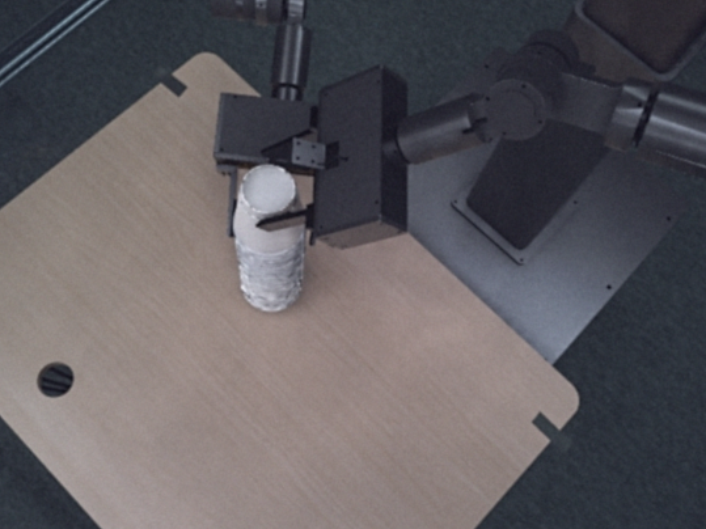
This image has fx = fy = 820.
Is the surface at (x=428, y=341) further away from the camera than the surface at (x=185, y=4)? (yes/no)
No.
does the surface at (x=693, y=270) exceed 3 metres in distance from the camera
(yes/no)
No.
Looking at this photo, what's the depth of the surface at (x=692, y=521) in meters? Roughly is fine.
1.9
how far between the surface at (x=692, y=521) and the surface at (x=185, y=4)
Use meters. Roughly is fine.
1.8
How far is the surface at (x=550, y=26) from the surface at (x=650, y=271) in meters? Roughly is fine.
0.7
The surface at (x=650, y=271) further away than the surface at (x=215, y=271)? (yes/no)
Yes.
